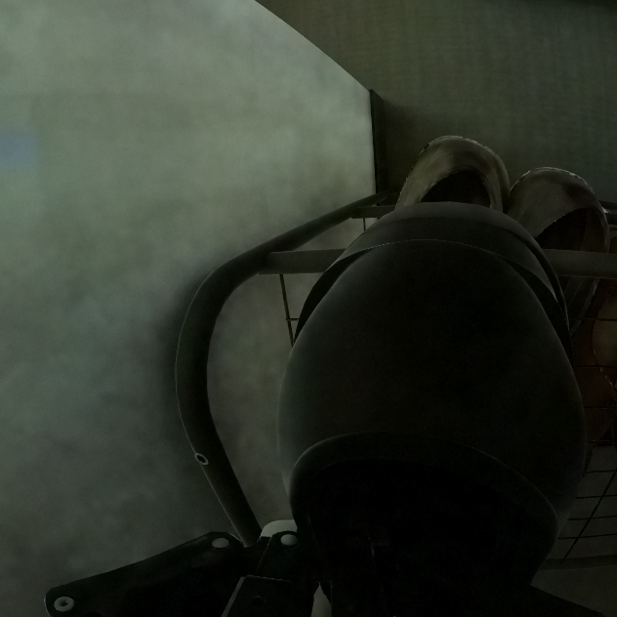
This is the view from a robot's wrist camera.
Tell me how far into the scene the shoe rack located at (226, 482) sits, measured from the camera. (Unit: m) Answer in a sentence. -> The estimated depth of the shoe rack located at (226, 482) from the camera is 0.152 m.
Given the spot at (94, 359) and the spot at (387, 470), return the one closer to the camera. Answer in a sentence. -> The spot at (94, 359) and the spot at (387, 470) differ in depth, and the closer of them is the spot at (94, 359).
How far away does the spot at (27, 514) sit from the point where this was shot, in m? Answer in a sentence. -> The image puts the spot at (27, 514) at a depth of 0.076 m.
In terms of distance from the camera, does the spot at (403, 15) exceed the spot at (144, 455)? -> Yes.
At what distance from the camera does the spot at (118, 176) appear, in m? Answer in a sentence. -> Looking through the camera, the spot at (118, 176) is about 0.119 m away.
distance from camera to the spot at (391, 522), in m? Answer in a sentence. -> The spot at (391, 522) has a depth from the camera of 0.151 m.
